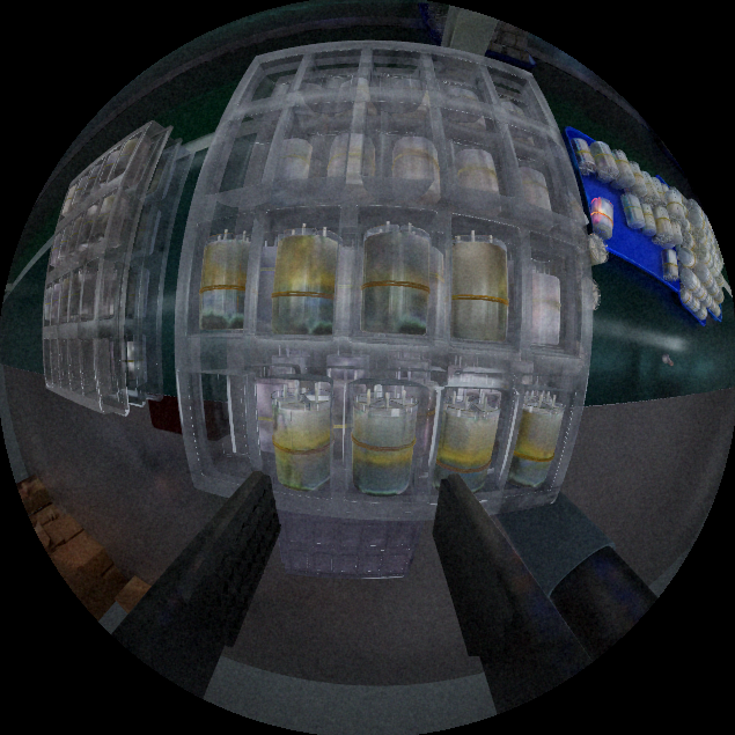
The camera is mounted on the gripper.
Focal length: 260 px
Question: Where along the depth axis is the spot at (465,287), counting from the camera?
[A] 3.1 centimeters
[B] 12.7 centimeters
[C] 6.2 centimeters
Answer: [B] 12.7 centimeters

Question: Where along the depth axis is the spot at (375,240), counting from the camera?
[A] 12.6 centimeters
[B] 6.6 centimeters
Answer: [A] 12.6 centimeters

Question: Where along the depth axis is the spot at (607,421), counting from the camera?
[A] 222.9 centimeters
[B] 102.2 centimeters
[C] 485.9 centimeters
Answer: [B] 102.2 centimeters

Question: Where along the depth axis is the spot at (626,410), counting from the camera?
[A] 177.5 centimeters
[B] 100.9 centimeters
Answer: [B] 100.9 centimeters

